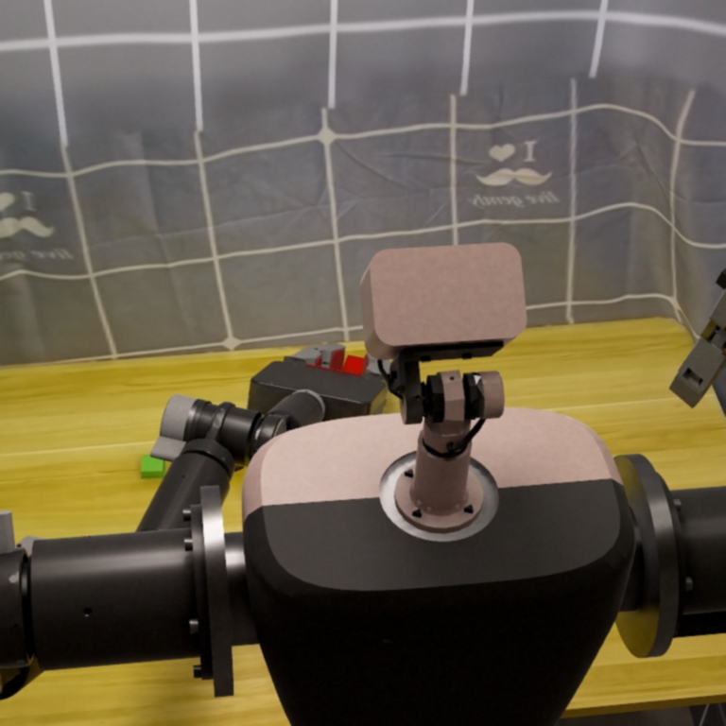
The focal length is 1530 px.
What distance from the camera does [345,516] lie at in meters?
1.150

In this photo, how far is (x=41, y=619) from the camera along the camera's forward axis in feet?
3.792

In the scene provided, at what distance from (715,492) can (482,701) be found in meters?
0.255

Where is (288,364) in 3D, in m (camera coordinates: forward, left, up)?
(1.854, 0.090, -0.002)

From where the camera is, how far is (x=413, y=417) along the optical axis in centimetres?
107.8

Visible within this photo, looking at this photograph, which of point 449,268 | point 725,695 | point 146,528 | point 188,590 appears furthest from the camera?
point 725,695

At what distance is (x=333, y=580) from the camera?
3.639ft

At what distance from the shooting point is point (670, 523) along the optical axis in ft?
3.893

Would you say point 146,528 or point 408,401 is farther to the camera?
point 146,528

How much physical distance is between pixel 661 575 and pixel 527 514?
0.118 m

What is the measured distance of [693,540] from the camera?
1217 millimetres

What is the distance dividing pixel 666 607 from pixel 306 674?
283 millimetres

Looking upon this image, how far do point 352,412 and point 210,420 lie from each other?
209 millimetres

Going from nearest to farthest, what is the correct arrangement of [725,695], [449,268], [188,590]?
1. [449,268]
2. [188,590]
3. [725,695]

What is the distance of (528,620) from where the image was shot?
114.0cm

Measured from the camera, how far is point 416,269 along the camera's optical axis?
42.09 inches

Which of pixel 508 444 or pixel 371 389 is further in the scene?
pixel 371 389

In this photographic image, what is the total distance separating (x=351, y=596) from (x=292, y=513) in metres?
0.084

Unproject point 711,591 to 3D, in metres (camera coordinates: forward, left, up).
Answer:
(1.225, -0.279, -0.183)

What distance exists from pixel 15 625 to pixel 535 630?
393 millimetres

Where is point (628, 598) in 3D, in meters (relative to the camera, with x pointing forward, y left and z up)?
(1.226, -0.212, -0.189)

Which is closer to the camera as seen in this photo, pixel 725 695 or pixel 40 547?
pixel 40 547

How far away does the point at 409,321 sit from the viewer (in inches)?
41.86
